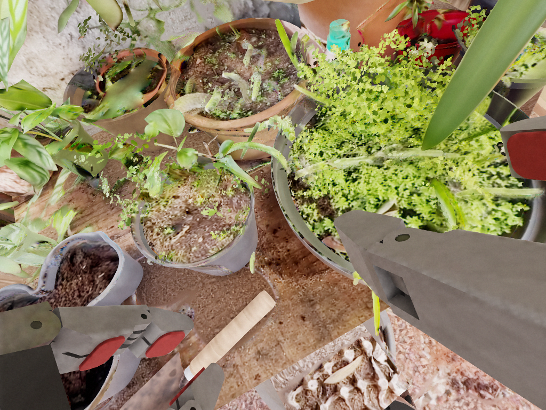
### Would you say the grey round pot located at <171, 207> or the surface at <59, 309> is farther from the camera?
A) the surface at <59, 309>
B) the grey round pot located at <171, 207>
B

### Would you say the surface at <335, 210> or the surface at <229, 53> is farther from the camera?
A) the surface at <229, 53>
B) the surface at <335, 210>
A

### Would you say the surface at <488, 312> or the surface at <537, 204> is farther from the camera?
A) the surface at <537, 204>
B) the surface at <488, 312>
A

